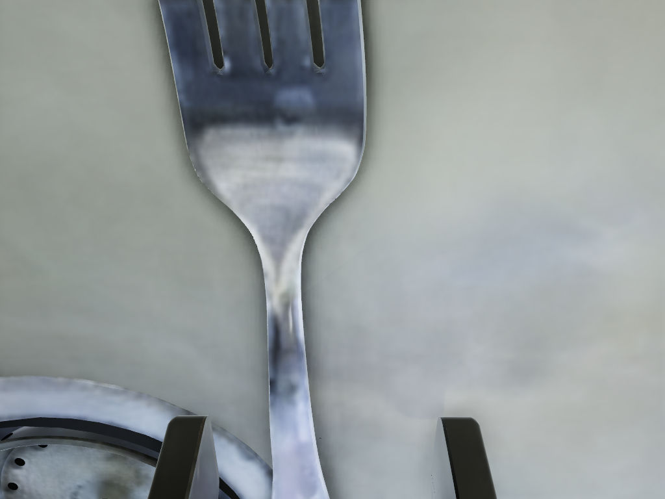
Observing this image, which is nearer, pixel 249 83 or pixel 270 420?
pixel 249 83

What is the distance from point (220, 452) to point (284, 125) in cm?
8.3

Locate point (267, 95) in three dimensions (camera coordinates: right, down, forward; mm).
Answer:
(-10, -23, 92)

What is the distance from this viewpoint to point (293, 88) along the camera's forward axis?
0.091 meters

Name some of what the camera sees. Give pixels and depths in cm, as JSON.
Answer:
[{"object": "silver fork", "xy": [257, 148], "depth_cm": 9.7}]

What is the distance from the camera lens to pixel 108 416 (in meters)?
0.137

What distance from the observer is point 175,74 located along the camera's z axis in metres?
0.089

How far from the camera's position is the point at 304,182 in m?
0.099

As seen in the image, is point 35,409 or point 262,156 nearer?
point 262,156

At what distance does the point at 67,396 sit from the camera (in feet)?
0.439

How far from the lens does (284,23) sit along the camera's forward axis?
0.084 metres

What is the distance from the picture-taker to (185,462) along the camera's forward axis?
3.94 inches

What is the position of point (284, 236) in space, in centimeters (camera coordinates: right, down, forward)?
(-0.8, -0.2, 10.1)

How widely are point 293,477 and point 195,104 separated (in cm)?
8.0

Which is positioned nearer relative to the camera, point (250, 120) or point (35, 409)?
point (250, 120)

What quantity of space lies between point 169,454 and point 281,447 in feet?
0.090

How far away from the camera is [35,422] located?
13.9cm
